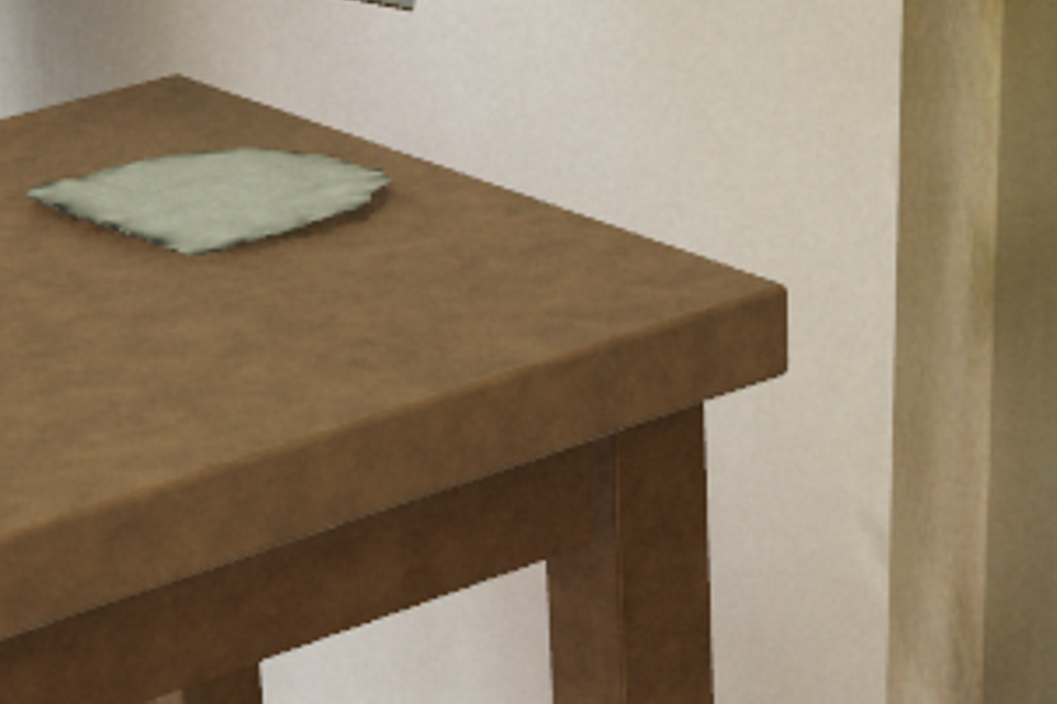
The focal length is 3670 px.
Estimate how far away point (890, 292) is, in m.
1.589
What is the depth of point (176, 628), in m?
1.122
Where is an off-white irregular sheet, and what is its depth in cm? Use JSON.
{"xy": [162, 204], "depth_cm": 130.7}
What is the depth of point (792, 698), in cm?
169.8
